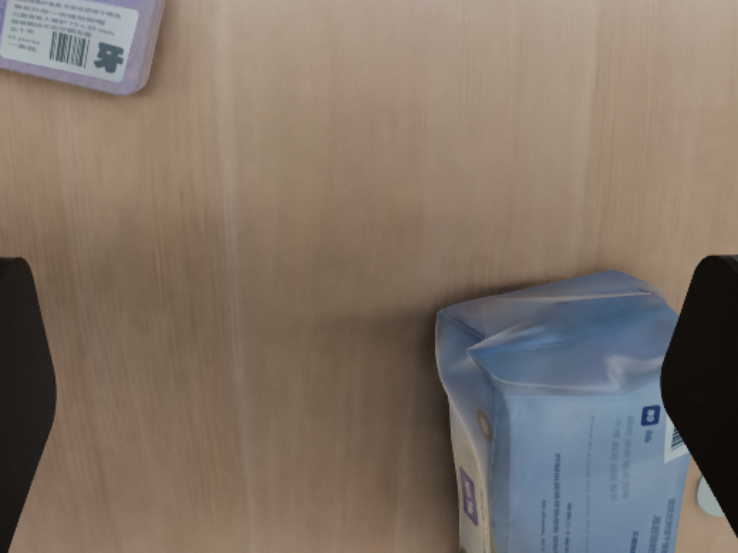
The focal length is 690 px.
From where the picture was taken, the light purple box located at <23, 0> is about 268 mm away.
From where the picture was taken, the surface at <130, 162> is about 325 mm away.
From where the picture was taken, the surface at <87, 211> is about 331 mm away.
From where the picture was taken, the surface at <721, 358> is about 70 mm away.
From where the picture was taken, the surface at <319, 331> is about 370 mm away.
